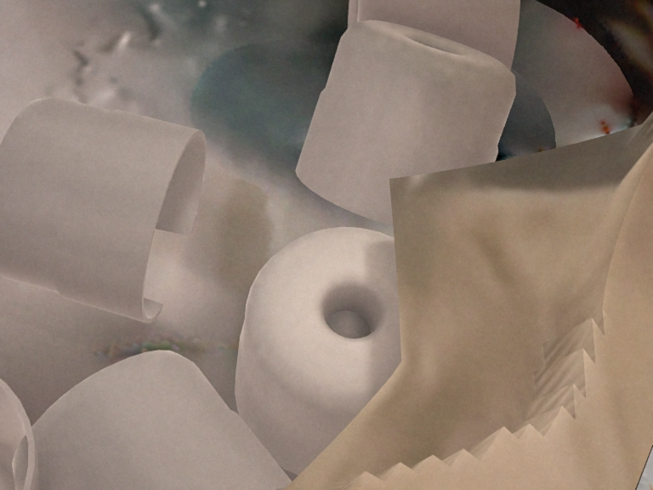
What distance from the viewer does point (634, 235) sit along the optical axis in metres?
0.229

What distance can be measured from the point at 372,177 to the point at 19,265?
107mm

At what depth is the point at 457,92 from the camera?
323 millimetres

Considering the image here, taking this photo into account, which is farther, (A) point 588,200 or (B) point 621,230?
(A) point 588,200

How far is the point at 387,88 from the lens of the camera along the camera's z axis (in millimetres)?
325

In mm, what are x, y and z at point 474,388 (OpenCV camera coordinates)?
(32, 31, 242)

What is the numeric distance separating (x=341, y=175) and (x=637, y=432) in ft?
0.496

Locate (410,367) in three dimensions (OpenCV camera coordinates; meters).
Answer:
(0.019, 0.028, 0.251)

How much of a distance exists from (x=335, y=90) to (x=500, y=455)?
166 millimetres

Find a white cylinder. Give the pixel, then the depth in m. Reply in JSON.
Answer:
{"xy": [386, 85], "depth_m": 0.325}

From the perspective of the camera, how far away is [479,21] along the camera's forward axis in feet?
1.204

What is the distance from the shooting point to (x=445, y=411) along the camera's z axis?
0.781 ft

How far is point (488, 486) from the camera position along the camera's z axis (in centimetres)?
19.7

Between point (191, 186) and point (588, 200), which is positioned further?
point (191, 186)

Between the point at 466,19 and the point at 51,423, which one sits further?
the point at 466,19

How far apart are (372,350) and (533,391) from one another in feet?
0.208

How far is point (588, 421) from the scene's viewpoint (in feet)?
0.673

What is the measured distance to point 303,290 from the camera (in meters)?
0.299
